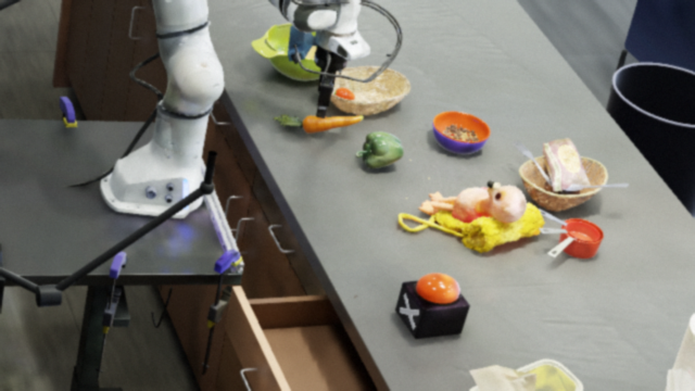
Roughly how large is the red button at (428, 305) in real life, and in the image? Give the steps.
True span ≈ 15.0 cm
Edge pixels: (395, 309), (466, 301)
Span in the image = √((466 - 395)² + (309 - 301)²) = 71 px
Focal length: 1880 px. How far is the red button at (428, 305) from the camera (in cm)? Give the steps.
Depth = focal length · true span / span in the image = 1880 · 15.0 / 71 = 397.2 cm
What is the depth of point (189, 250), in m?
3.990
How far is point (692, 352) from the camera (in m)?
3.560
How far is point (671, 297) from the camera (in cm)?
404.1
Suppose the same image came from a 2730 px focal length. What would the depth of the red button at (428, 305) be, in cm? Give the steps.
Depth = focal length · true span / span in the image = 2730 · 15.0 / 71 = 576.8 cm
